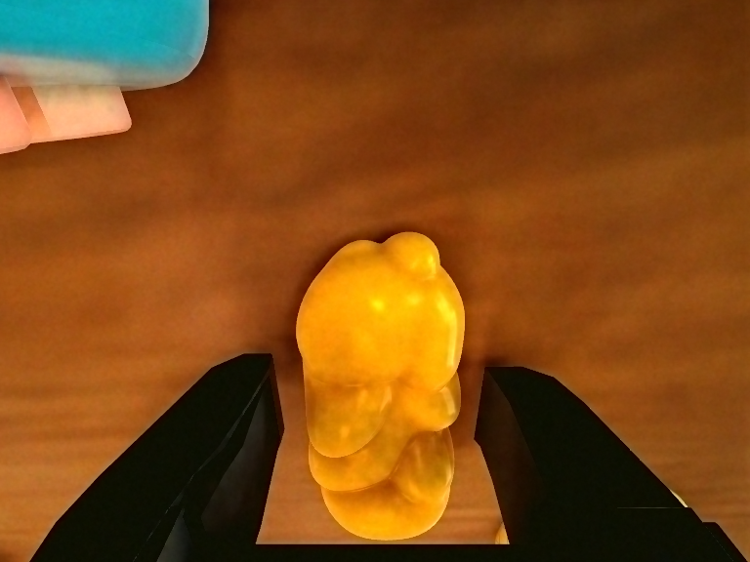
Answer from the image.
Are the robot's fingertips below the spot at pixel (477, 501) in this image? no
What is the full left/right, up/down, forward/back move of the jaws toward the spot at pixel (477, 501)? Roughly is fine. right 3 centimetres, down 6 centimetres and forward 1 centimetre
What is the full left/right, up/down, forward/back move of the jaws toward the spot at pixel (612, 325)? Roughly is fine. right 6 centimetres, up 1 centimetre and forward 1 centimetre
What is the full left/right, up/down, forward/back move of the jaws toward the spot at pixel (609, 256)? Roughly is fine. right 5 centimetres, up 3 centimetres and forward 1 centimetre
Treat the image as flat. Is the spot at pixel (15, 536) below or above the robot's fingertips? below
